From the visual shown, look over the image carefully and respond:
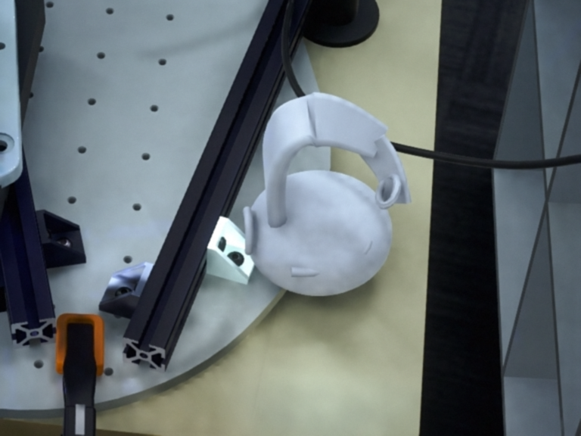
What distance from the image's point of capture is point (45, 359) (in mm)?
1086

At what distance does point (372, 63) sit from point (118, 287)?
0.829 ft

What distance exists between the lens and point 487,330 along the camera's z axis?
6.833ft

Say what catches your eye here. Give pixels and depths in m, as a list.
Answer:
- headset (316, 218): 1.099 m

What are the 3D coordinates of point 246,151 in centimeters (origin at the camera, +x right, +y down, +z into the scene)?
(-2.7, -4.0, 115.7)

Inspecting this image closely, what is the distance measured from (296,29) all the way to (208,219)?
0.543ft

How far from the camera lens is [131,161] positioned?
1179mm

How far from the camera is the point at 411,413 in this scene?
109.0 cm

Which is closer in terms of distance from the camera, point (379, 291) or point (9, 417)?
point (9, 417)

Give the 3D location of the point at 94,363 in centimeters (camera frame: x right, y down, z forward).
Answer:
(-11.0, 8.1, 106.1)

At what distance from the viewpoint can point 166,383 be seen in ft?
3.555

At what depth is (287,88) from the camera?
48.17 inches

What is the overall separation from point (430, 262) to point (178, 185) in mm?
995

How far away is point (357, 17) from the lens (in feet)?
4.174

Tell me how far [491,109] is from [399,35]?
1028 millimetres

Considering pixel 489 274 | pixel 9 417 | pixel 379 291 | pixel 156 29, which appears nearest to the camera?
pixel 9 417

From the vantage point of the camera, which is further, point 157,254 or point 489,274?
point 489,274

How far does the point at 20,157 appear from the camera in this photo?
43.77 inches
